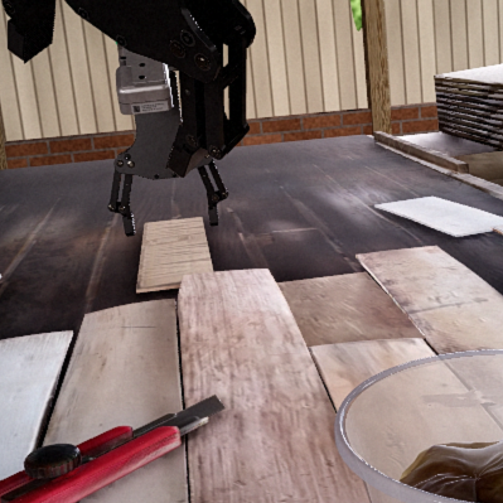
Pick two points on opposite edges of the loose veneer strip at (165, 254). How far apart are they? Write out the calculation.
True size ≈ 6.4 cm
Endpoints: (139, 258), (209, 250)
Size in pixels = sqrt((209 - 139)^2 + (258 - 250)^2) = 70 px
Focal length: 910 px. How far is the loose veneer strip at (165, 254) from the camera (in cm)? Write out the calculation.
Depth = focal length * true size / size in pixels = 910 * 6.4 / 70 = 83.2 cm
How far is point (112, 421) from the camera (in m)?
0.464
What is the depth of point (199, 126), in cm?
33.7
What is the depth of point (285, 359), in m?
0.531
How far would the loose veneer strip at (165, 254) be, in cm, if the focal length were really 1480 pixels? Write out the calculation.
Depth = focal length * true size / size in pixels = 1480 * 6.4 / 70 = 135.3 cm
